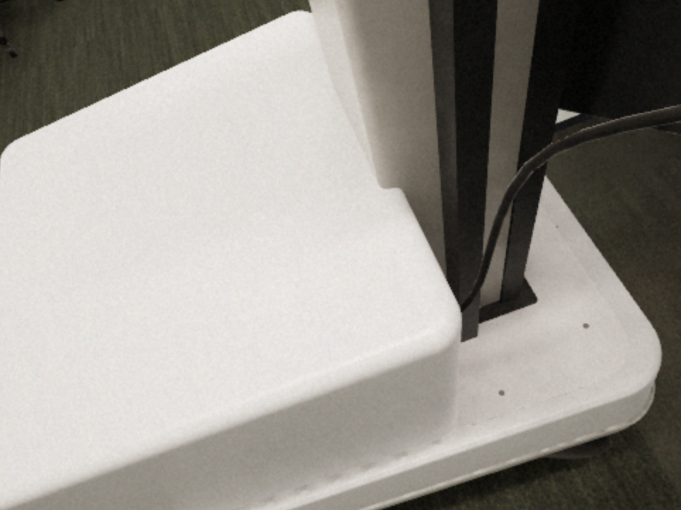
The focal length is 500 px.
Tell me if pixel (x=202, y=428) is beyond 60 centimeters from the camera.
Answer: nope
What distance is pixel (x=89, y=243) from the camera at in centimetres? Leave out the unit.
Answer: 48.1
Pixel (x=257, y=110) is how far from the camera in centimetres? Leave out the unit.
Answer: 51.8
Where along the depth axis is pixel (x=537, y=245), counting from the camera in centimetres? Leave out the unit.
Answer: 72.4
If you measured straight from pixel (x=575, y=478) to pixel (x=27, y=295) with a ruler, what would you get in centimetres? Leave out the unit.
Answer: 92.8
